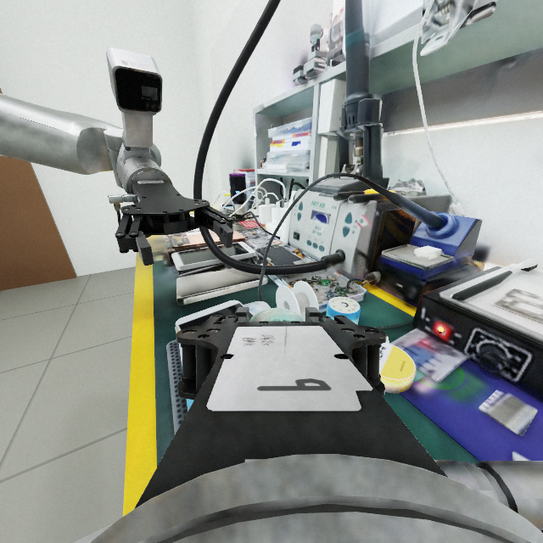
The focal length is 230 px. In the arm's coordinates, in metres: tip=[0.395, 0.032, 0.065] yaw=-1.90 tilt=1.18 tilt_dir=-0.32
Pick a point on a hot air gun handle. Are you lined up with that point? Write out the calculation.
Hot air gun handle: pixel (361, 15)
Where the gripper would land if lowered straight down: (277, 350)
Error right in the picture ≈ 0.125 m
Error up in the picture ≈ 0.309 m
Picture right, in the arm's axes = (cos(yaw), sin(yaw)) = (cos(-1.90), sin(-1.90)) = (-0.323, -0.946)
Picture up, in the arm's axes = (-sin(yaw), cos(yaw)) = (0.946, -0.323)
Move = error right × picture right + error up × picture up = 0.125 × (-0.323, -0.946) + 0.309 × (0.946, -0.323) = (0.252, -0.218) m
Target = tip + move = (0.395, 0.032) + (0.252, -0.218) = (0.647, -0.186) m
Length of the move = √(0.252² + (-0.218)²) = 0.333 m
Lined up (within 0.02 m)? 0.333 ≥ 0.02, so no
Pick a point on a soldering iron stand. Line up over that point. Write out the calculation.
Soldering iron stand: pixel (461, 236)
Where the gripper would land if lowered straight down: (277, 350)
Error right in the picture ≈ 0.267 m
Error up in the picture ≈ 0.181 m
Picture right, in the arm's axes = (cos(yaw), sin(yaw)) = (cos(-1.90), sin(-1.90)) = (-0.323, -0.946)
Picture up, in the arm's axes = (-sin(yaw), cos(yaw)) = (0.946, -0.323)
Move = error right × picture right + error up × picture up = 0.267 × (-0.323, -0.946) + 0.181 × (0.946, -0.323) = (0.085, -0.311) m
Target = tip + move = (0.395, 0.032) + (0.085, -0.311) = (0.480, -0.279) m
Length of the move = √(0.085² + (-0.311)²) = 0.322 m
Lined up before the move (within 0.02 m)? 0.322 ≥ 0.02, so no
